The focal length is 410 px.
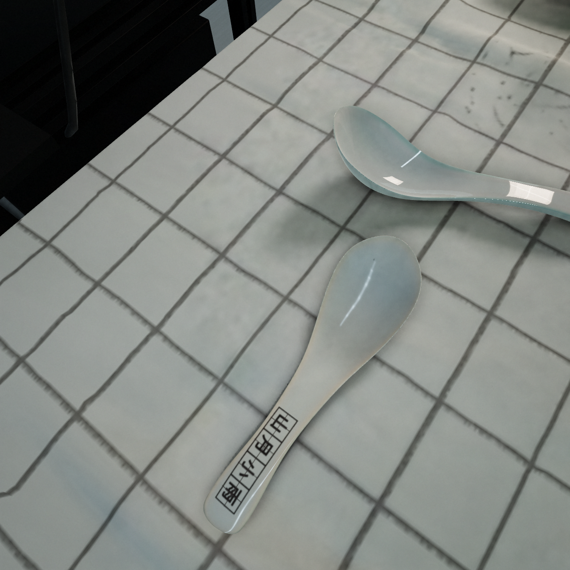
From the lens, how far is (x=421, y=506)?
15.5 cm

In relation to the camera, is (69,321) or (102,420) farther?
(69,321)

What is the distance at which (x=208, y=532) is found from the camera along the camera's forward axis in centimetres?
15.0

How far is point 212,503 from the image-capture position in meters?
0.154

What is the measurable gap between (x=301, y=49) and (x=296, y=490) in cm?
24.9

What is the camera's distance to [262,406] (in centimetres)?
17.3

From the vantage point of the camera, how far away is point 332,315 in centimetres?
18.2

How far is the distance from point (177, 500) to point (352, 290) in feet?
0.357

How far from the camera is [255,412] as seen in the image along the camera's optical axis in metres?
0.172

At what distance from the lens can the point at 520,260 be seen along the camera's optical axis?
194 millimetres

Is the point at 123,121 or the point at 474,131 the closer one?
the point at 474,131

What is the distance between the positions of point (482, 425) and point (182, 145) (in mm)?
203

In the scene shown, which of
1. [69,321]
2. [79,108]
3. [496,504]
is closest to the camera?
[496,504]

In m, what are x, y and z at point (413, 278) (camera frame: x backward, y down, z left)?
(-0.166, -0.003, -0.051)

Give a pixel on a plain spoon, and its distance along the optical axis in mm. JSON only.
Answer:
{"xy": [384, 156], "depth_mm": 214}

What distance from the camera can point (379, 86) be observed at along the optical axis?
24.5 cm

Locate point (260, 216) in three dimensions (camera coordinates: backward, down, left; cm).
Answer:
(-21.1, -3.5, 1.2)

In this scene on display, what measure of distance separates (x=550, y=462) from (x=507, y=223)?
0.108 metres
